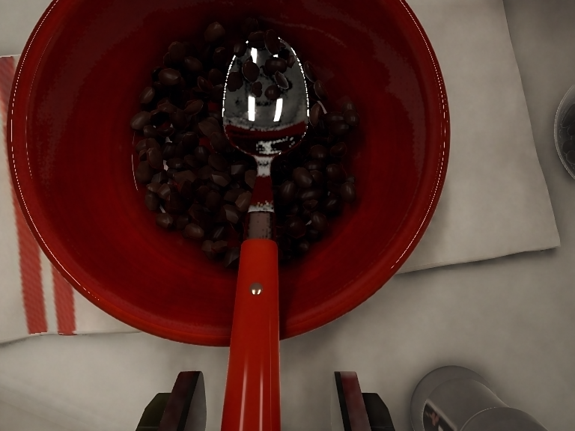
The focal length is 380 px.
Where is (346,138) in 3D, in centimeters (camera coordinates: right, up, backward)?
(3.0, 3.9, -19.3)

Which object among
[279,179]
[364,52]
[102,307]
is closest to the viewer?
[102,307]

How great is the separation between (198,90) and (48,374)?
15.9 centimetres

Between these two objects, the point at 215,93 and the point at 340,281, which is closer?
the point at 340,281

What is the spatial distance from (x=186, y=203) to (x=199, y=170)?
0.02 m

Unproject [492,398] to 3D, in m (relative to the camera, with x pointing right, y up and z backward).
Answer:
(0.087, -0.078, -0.161)

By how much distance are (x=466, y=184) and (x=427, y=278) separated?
2.06 inches

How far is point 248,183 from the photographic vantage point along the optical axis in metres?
0.17

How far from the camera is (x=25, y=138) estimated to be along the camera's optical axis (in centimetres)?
14.1

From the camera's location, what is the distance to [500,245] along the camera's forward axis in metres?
0.19

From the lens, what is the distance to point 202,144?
0.19m

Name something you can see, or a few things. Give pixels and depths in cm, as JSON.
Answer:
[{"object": "red handled spoon", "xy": [255, 374], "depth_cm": 11.5}, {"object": "dark beans", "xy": [286, 195], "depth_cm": 17.6}]

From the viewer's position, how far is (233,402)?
11.2 cm

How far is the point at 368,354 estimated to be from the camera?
0.629 feet

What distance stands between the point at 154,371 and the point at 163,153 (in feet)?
0.36

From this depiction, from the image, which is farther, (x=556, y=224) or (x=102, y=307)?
(x=556, y=224)

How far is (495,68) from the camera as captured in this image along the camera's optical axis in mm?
201

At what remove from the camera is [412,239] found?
0.447 feet
